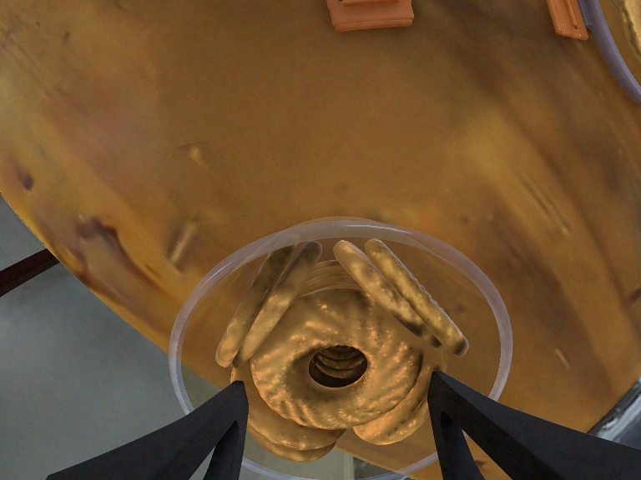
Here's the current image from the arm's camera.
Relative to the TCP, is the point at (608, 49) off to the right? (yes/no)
yes
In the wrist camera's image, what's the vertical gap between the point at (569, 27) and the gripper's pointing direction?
You need 15.5 centimetres up.
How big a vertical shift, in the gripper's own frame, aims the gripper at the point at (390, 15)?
Roughly 13.9 centimetres up.
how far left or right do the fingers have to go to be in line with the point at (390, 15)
Looks like 2.2 centimetres to the right.
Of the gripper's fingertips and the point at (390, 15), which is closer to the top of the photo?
The point at (390, 15) is nearer the top of the photo than the gripper's fingertips.
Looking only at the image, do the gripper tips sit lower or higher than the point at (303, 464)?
The gripper tips are higher in the image.
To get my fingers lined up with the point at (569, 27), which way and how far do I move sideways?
I'd say 12.0 centimetres to the right.
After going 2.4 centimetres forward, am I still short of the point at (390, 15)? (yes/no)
yes
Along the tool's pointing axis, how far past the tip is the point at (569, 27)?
4.8 centimetres more.
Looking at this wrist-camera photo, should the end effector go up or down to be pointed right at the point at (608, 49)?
Camera frame says up.
